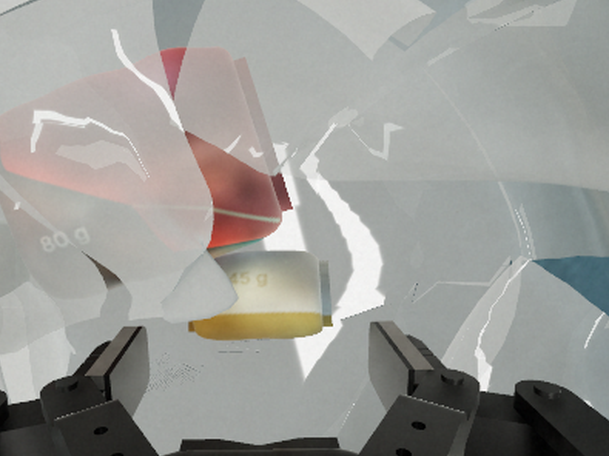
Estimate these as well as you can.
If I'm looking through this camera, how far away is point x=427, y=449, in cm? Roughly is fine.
Around 7 cm

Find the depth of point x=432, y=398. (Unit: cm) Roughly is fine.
Around 10 cm

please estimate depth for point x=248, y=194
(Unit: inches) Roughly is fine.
Around 6 in

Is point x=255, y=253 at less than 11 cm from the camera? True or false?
False

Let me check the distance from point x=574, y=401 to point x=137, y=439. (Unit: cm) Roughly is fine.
Around 9 cm

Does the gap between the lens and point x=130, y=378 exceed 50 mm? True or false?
True

